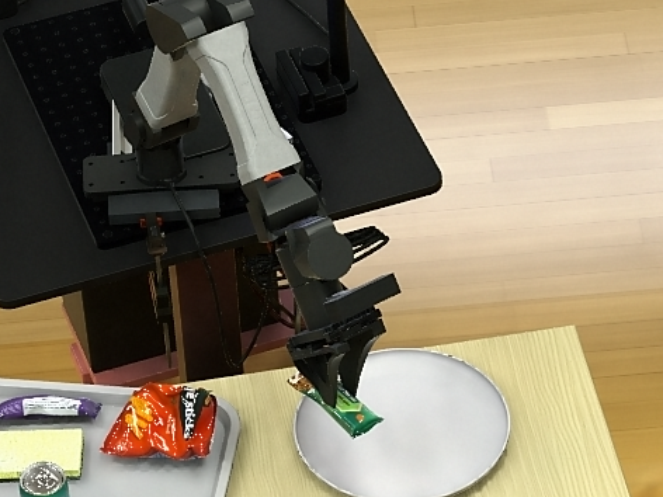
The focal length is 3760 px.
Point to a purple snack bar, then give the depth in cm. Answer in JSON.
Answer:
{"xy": [44, 405], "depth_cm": 462.1}

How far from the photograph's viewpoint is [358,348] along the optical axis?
14.611 feet

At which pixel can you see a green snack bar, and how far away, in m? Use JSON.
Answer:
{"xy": [356, 416], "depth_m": 4.469}

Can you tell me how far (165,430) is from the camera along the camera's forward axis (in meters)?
4.559

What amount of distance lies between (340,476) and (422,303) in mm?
1280

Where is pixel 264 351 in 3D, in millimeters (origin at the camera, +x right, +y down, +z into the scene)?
(-99, 154, 5594)

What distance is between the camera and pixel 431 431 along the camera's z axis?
4.598 metres

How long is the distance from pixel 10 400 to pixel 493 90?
1734 millimetres

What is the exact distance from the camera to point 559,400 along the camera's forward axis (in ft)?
15.209

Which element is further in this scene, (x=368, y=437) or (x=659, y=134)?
(x=659, y=134)

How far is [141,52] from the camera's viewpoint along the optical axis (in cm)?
497.7

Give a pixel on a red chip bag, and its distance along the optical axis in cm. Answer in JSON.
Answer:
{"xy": [148, 419], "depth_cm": 456.9}

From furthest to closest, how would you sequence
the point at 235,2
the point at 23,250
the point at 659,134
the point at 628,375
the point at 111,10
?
1. the point at 659,134
2. the point at 628,375
3. the point at 111,10
4. the point at 23,250
5. the point at 235,2

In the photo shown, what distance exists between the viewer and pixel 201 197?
4.786m

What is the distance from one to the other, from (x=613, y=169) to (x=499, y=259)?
0.277 m

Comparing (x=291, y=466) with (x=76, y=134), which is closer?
(x=291, y=466)

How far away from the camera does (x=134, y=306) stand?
5.486 m

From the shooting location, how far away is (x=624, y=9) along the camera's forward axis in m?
6.319

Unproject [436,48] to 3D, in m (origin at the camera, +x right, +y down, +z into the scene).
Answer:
(0.174, -0.334, 6.266)

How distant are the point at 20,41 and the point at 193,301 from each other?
1.437 ft
